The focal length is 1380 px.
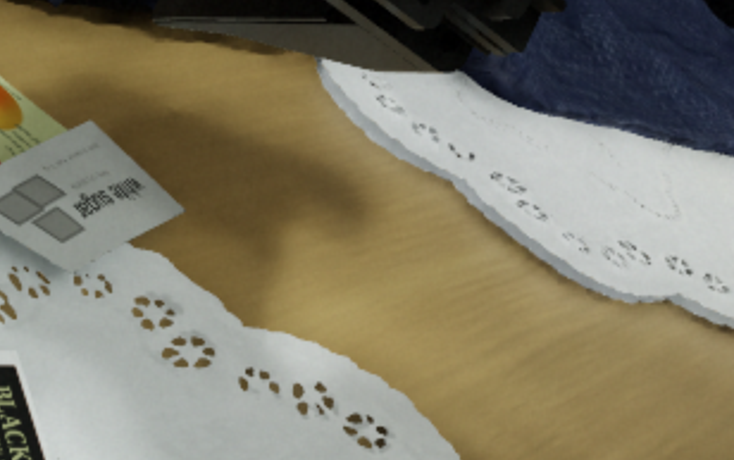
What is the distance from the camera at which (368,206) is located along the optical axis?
17.71 inches

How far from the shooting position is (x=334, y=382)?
36.6cm

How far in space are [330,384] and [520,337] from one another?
0.091 meters

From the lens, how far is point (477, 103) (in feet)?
1.787

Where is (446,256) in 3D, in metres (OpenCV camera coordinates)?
(0.026, 0.009, 0.450)

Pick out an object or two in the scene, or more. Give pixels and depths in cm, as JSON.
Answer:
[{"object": "white doily", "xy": [725, 184], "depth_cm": 60.3}, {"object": "sugar packet", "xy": [46, 184], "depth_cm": 36.1}]

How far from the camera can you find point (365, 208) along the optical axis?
44.8 centimetres

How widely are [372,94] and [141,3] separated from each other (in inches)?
3.68

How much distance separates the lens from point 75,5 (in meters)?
0.455

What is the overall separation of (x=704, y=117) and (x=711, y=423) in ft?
0.676

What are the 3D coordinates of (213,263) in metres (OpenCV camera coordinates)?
(-0.043, 0.009, 0.385)

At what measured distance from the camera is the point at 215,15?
0.285 meters

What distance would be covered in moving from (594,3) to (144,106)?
0.909 ft

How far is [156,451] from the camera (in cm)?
31.7

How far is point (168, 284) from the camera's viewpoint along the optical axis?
1.191 ft
